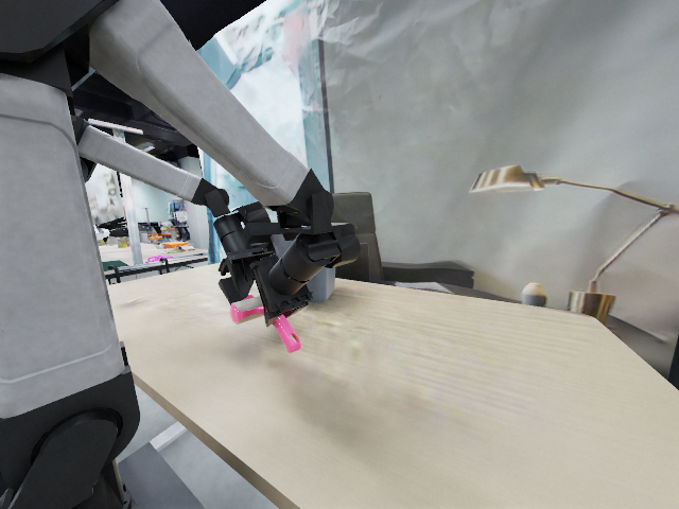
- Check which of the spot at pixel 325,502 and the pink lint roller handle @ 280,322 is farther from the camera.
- The pink lint roller handle @ 280,322
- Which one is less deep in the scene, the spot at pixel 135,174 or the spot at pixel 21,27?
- The spot at pixel 21,27
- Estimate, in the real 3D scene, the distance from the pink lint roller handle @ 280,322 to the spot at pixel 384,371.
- 202 millimeters
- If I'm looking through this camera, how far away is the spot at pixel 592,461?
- 246 millimeters
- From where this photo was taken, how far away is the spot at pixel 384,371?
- 394 millimeters
